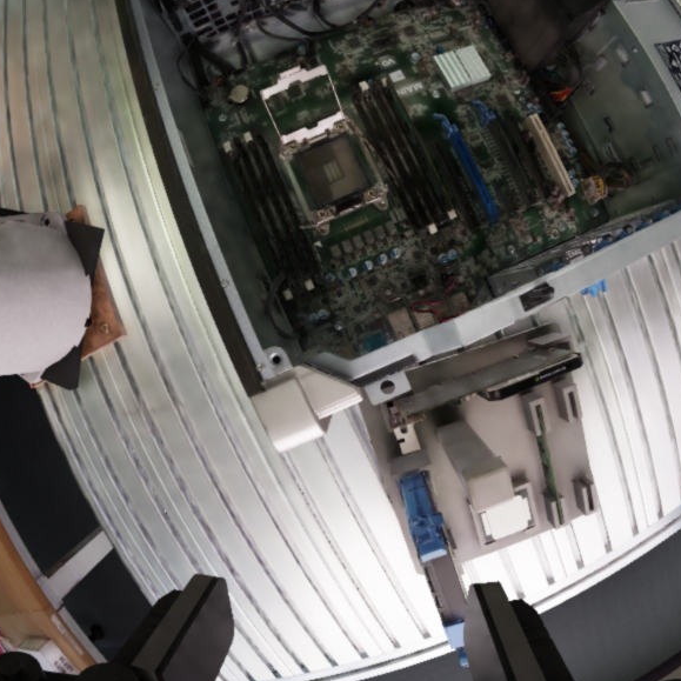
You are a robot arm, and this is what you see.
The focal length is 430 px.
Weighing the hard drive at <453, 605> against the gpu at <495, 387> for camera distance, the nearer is the hard drive.
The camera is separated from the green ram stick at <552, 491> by 37.9 centimeters.
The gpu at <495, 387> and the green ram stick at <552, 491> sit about 16.0 centimeters from each other.
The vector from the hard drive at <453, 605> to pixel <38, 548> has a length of 189.5 centimeters.
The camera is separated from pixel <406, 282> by 37.2 centimeters.
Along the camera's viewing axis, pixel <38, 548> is 138.0 centimeters out.
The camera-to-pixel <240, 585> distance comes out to 44.3 centimeters.
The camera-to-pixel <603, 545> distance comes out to 40.5 centimeters.
